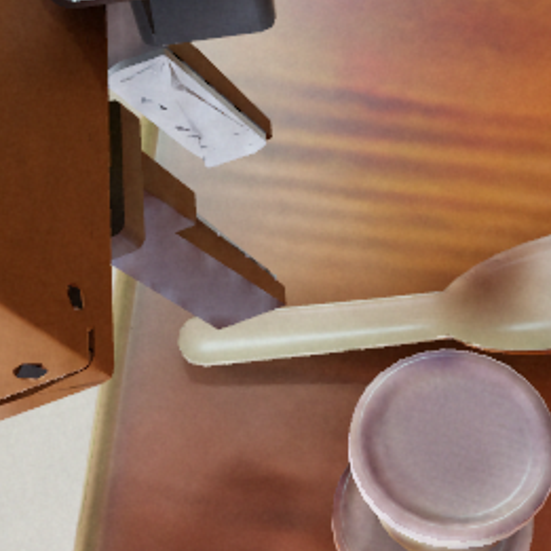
Query: Tell me how far into the scene the sauce cup @ (450, 467) sits, measured from the camera. Answer in a sentence.
Result: Along the camera's viewing axis, the sauce cup @ (450, 467) is 16.3 inches out.
Query: What's the grasp width for the sauce cup @ (450, 467)? Answer in a sentence.
Result: To fit around the sauce cup @ (450, 467), the fingers should spread 1.6 inches.
